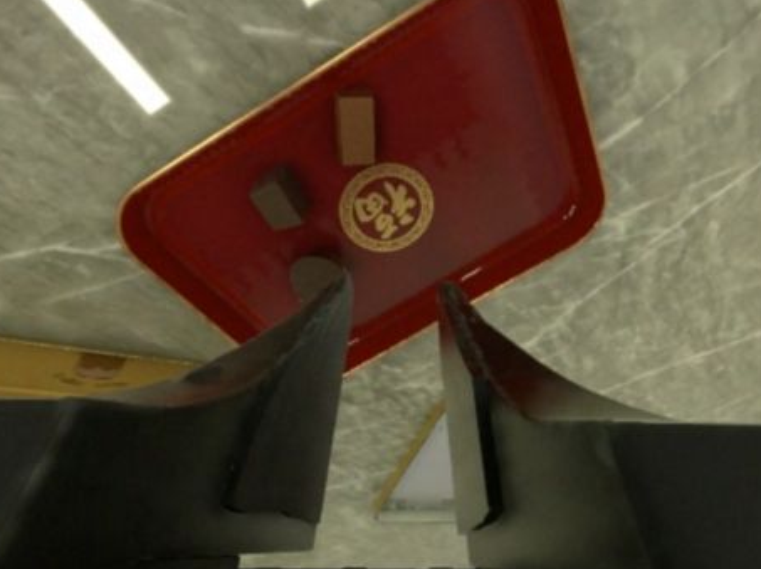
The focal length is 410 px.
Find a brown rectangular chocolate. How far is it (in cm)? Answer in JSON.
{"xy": [360, 123], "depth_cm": 20.2}
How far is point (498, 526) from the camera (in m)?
0.069
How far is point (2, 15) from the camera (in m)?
0.165
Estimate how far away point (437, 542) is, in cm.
48.8
